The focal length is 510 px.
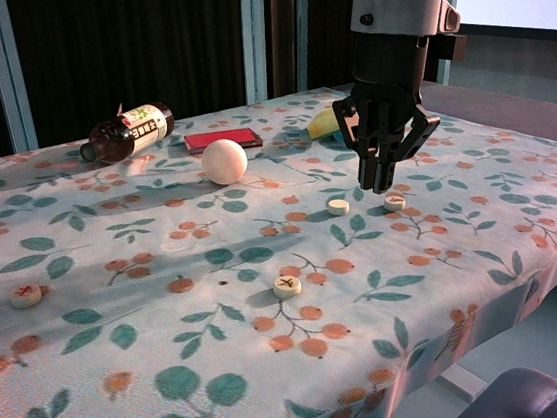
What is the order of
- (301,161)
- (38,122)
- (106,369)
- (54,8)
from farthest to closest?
(38,122)
(54,8)
(301,161)
(106,369)

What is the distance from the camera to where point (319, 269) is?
0.51m

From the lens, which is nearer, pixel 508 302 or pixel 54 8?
pixel 508 302

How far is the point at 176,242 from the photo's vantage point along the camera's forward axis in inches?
22.42

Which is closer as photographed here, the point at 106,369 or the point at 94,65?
the point at 106,369

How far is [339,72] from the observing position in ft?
4.90

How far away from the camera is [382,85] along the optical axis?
0.55m

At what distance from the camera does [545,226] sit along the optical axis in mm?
573

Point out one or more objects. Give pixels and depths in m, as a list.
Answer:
- dark brown bottle (146, 125): 0.833 m

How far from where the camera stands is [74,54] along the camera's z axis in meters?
1.03

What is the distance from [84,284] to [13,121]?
66.9 cm

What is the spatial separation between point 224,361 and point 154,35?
831 mm

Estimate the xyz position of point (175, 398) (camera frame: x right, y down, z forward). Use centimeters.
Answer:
(-7.2, 13.3, 36.1)

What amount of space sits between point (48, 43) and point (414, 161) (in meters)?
0.74

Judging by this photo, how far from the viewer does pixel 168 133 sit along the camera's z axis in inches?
35.55

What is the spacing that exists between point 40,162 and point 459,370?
1090 mm

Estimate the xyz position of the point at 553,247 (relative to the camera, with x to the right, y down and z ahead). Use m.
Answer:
(0.297, 0.041, 0.556)

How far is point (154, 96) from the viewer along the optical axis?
43.09 inches
